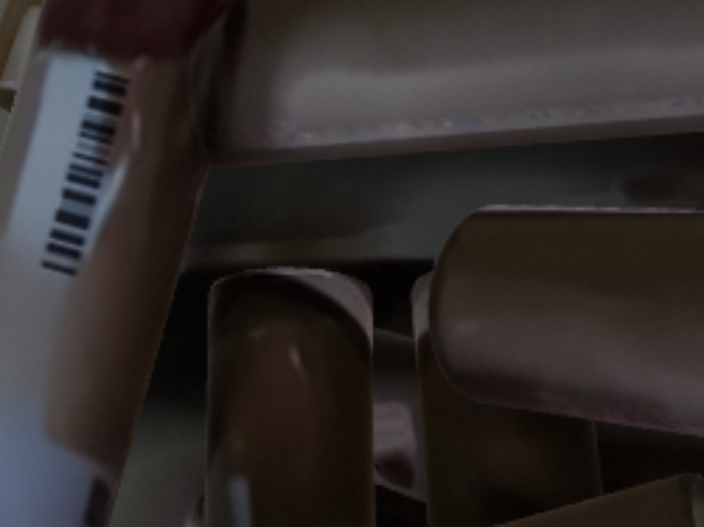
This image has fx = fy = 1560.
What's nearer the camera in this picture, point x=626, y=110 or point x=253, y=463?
point x=626, y=110
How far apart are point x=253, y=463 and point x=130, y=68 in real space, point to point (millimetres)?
120
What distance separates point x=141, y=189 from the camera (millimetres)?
418
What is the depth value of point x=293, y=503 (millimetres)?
448
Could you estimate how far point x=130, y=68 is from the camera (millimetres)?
414
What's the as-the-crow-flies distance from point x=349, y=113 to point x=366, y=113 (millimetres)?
5
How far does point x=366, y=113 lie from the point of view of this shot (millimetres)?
402
